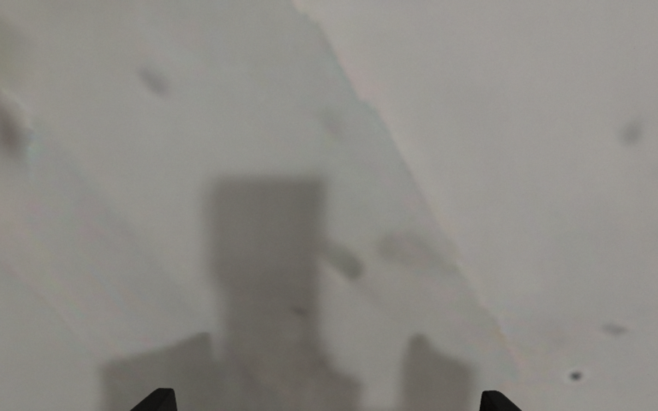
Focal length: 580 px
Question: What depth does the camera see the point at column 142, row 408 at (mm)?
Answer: 93

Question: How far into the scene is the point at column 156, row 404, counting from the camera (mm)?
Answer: 95

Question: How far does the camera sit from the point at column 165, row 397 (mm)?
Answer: 98

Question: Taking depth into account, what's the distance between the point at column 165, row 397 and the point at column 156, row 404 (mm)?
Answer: 3

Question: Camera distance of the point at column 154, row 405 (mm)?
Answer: 94

